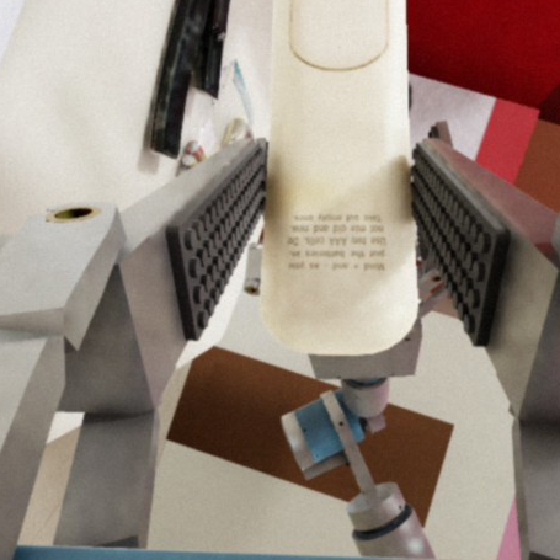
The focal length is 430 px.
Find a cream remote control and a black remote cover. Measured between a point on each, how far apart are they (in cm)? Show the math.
Cream remote control: pixel (351, 126), depth ≈ 12.5 cm
Black remote cover: pixel (171, 122), depth ≈ 36.6 cm
Gap across the image ≈ 16.3 cm
Depth gap = 36.6 - 12.5 = 24.1 cm
Total distance = √(gap across the image² + depth gap²) = √(16.3² + 24.1²) = 29.1 cm
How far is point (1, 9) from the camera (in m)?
0.177
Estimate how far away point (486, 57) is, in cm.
104.4
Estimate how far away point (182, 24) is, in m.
0.325
